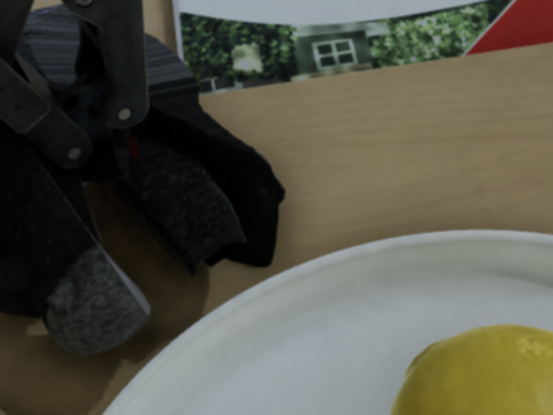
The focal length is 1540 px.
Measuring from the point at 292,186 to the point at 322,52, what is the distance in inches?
3.24

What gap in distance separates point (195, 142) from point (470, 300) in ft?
0.334

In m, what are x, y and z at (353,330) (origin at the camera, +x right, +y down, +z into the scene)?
(0.024, 0.039, 0.481)

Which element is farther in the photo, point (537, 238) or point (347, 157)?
point (347, 157)

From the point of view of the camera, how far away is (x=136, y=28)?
1.452ft

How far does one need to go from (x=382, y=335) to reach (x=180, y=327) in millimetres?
66

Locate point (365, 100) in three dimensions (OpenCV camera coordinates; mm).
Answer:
(31, -37, 533)

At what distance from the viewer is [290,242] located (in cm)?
50.7

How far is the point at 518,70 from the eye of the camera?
1.748 feet

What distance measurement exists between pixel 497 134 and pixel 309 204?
6.8 centimetres

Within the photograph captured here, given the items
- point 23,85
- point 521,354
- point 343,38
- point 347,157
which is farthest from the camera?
point 343,38

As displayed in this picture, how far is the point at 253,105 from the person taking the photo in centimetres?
53.7

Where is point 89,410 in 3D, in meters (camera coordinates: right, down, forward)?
(-0.059, 0.064, 0.483)

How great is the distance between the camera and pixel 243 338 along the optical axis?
0.479 m

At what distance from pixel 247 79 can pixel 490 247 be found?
141mm

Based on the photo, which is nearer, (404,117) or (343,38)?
(404,117)

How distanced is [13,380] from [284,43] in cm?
17.4

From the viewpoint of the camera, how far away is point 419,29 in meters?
0.582

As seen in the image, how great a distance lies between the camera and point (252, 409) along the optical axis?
47.1 cm

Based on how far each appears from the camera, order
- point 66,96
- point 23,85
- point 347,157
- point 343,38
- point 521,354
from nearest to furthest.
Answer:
1. point 521,354
2. point 23,85
3. point 66,96
4. point 347,157
5. point 343,38

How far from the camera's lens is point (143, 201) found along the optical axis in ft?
1.589

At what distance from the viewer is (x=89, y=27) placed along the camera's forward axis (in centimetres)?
45.4
